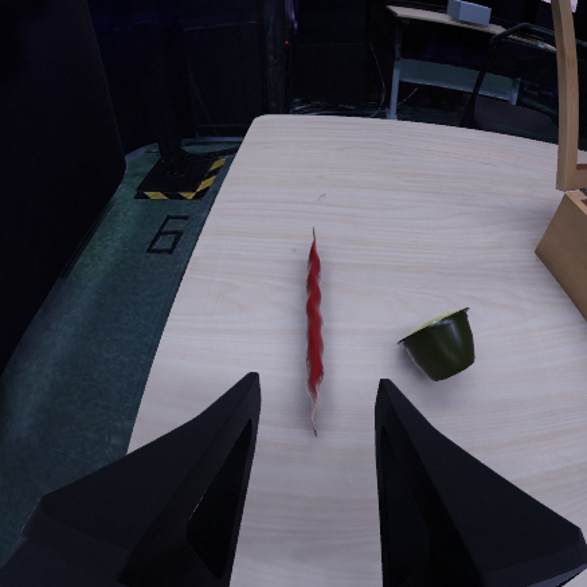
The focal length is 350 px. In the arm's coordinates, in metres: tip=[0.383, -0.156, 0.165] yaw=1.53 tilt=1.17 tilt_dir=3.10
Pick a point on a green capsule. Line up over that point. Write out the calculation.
Green capsule: at (445, 349)
Going straight down, the gripper lands at: (314, 457)
Offset right in the picture ≈ 0.074 m
Offset up in the picture ≈ 0.057 m
Picture right, in the arm's axes = (cos(yaw), sin(yaw)) = (cos(1.53), sin(1.53)) = (0.041, 0.999)
Picture up, in the arm's axes = (-sin(yaw), cos(yaw)) = (-0.999, 0.041)
Move = offset right * picture right + offset up * picture up = 0.074 * (0.041, 0.999) + 0.057 * (-0.999, 0.041) = (-0.054, 0.076) m
New position = tip + move = (0.383, -0.156) + (-0.054, 0.076) = (0.329, -0.080) m
Length of the move = sqrt((-0.054)^2 + 0.076^2) = 0.093 m
Lined up already (within 0.02 m)? 0.093 >= 0.02, so no
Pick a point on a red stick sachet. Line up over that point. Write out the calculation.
Red stick sachet: at (313, 312)
Going straight down, the gripper lands at: (314, 457)
Offset right in the picture ≈ -0.006 m
Offset up in the picture ≈ 0.087 m
Picture right, in the arm's axes = (cos(yaw), sin(yaw)) = (cos(1.53), sin(1.53)) = (0.041, 0.999)
Picture up, in the arm's axes = (-sin(yaw), cos(yaw)) = (-0.999, 0.041)
Move = offset right * picture right + offset up * picture up = -0.006 * (0.041, 0.999) + 0.087 * (-0.999, 0.041) = (-0.087, -0.002) m
New position = tip + move = (0.383, -0.156) + (-0.087, -0.002) = (0.296, -0.158) m
Length of the move = sqrt((-0.087)^2 + (-0.002)^2) = 0.087 m
Lined up already (within 0.02 m)? 0.087 >= 0.02, so no
